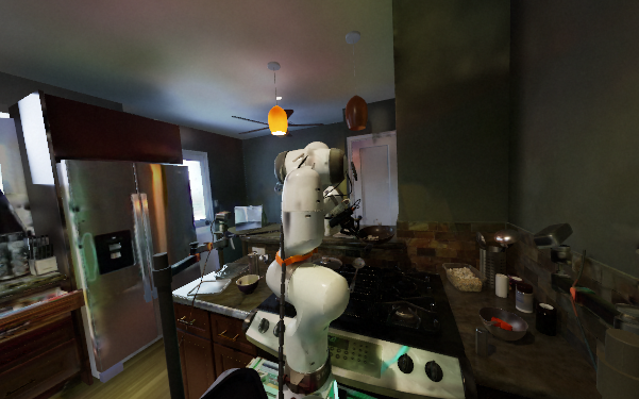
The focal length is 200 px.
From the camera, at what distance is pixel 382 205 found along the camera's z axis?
2773 millimetres

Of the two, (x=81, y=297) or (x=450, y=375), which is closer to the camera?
(x=450, y=375)

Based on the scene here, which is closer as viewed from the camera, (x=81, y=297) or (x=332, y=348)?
(x=332, y=348)

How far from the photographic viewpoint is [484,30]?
0.966 metres

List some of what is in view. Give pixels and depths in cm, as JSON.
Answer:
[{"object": "metal bowl", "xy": [517, 328], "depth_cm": 66.9}, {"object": "pan", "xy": [380, 231], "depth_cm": 114.3}, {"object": "stove grate", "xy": [392, 291], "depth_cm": 92.6}]

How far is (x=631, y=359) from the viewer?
0.230 meters

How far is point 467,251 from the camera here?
1.070 metres

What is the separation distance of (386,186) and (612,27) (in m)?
2.273

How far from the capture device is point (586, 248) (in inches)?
22.28

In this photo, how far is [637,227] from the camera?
1.437 feet

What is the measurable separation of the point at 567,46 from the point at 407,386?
3.697 ft

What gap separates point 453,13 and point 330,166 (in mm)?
1168

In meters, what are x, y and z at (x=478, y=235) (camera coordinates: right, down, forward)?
(0.797, 0.179, 0.997)

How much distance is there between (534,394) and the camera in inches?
19.87

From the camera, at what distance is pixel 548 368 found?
54.9cm

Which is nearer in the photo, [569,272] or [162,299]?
[162,299]

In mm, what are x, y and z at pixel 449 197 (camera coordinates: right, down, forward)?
(710, -13, 1092)

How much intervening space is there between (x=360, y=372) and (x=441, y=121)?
1.177m
